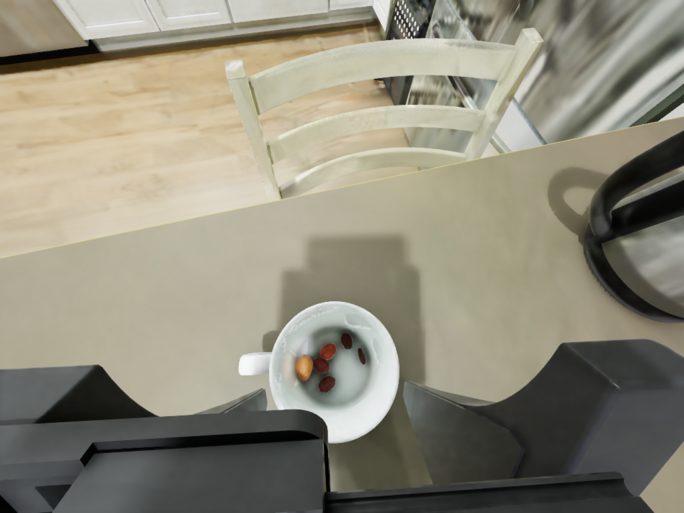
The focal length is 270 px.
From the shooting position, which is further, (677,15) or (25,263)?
(677,15)

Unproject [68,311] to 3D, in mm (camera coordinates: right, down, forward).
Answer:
(-268, 54, 266)

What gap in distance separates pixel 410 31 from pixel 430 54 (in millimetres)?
1149

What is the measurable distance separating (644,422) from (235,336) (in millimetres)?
271

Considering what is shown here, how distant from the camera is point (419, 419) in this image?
12.8 centimetres

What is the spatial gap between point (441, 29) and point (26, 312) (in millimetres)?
1353

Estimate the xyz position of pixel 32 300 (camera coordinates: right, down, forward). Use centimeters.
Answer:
(-30.6, 4.3, 26.8)

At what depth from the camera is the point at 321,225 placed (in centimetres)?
30.9

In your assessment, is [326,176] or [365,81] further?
[365,81]

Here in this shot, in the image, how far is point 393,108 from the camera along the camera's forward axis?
493 millimetres

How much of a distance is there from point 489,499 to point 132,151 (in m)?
1.902

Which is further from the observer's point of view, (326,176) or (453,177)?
(326,176)

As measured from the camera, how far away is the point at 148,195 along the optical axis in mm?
1352

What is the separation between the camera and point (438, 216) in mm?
318

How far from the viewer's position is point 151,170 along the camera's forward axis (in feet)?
4.609

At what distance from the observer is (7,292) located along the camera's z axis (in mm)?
270

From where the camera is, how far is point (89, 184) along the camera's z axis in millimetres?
1361
